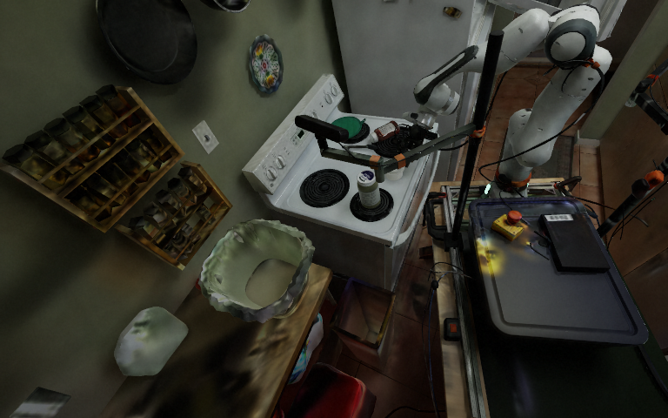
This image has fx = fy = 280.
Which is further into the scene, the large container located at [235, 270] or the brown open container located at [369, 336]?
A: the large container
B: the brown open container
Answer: B
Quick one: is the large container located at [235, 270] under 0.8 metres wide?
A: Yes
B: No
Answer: A
